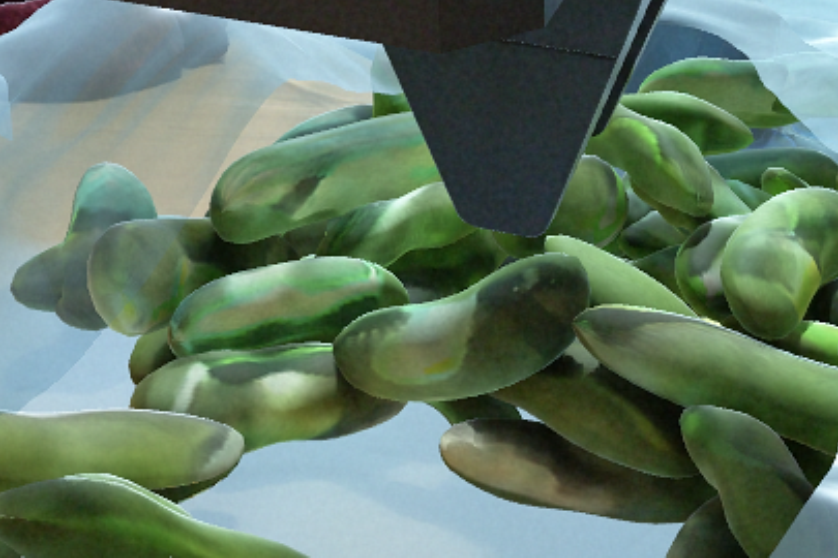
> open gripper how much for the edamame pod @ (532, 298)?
Around 1.4 centimetres, I'd say.
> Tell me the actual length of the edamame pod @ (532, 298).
It measures roughly 3.6 centimetres.
